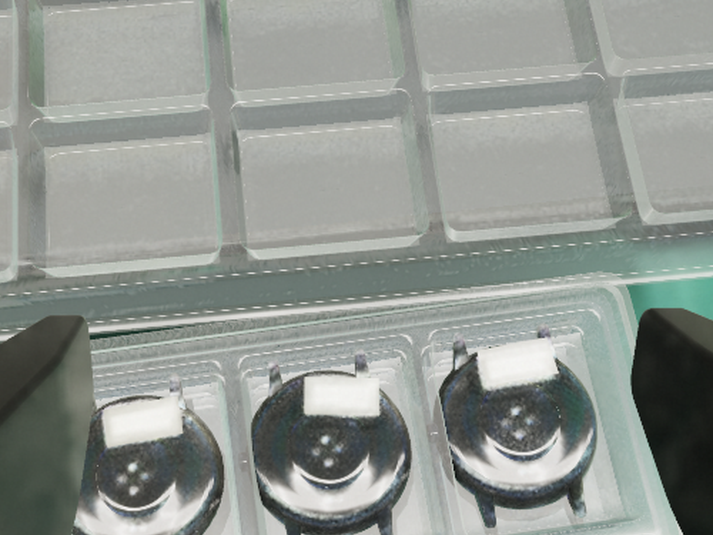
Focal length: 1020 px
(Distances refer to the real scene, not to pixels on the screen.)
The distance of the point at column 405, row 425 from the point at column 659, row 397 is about 18.3 cm.
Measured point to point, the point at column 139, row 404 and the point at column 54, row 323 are 18.3 cm apart.
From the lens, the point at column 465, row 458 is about 28.1 cm away.
